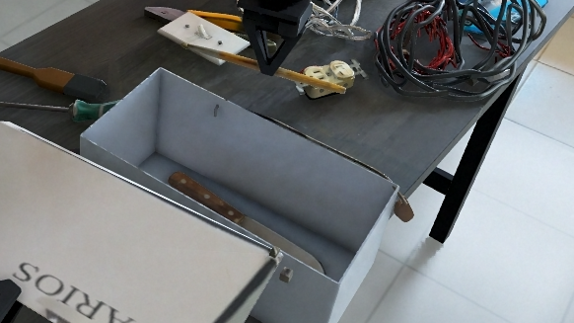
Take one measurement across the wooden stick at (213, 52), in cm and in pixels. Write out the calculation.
Actual span: about 9.8 cm
Endpoints: (182, 43), (259, 66)
Apparent span = sqrt((259 - 182)^2 + (66 - 43)^2) = 80 px
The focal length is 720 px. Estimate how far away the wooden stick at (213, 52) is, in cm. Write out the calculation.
Depth = focal length * actual span / apparent span = 720 * 9.8 / 80 = 88.2 cm
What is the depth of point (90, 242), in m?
0.563
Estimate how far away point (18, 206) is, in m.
0.586
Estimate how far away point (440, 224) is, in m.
1.745
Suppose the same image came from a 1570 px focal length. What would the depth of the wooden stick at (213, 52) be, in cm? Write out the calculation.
Depth = focal length * actual span / apparent span = 1570 * 9.8 / 80 = 192.3 cm
